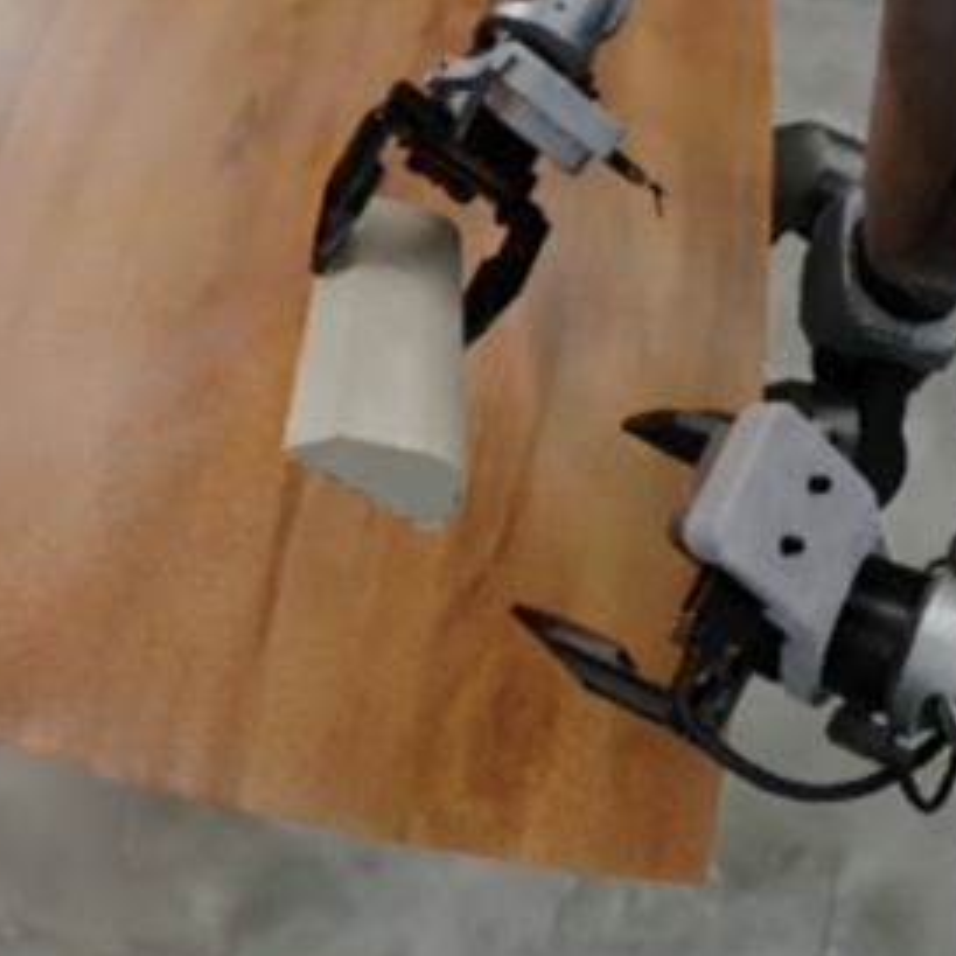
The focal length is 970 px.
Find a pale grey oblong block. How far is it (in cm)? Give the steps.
Location: (358, 344)
Edges: (301, 345), (461, 375)
Size in pixels = sqrt((461 - 301)**2 + (375 - 345)**2) = 163 px
Actual size ~ 6.3 cm
Depth = focal length * actual size / size in pixels = 970 * 6.3 / 163 = 37.5 cm
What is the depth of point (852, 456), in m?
0.64
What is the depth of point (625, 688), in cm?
31.7
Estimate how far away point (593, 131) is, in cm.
35.6
